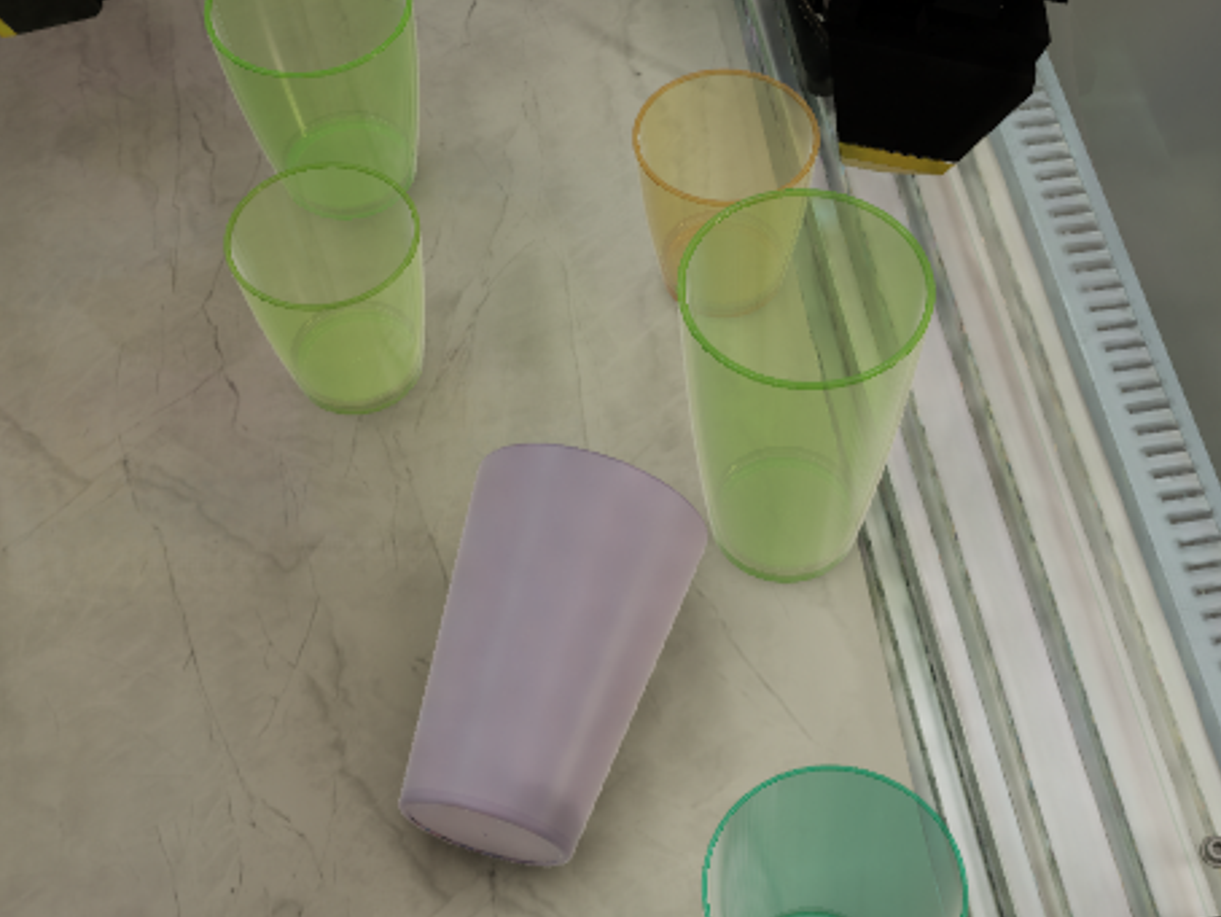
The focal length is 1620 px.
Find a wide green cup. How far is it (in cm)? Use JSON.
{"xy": [350, 79], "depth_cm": 63.9}
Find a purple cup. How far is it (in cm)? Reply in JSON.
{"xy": [555, 563], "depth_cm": 54.2}
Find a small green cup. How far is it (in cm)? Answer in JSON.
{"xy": [353, 313], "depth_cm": 60.0}
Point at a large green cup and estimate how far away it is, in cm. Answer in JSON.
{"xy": [781, 399], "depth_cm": 50.8}
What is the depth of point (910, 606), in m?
0.649
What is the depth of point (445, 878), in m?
0.572
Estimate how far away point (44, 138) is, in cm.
74.1
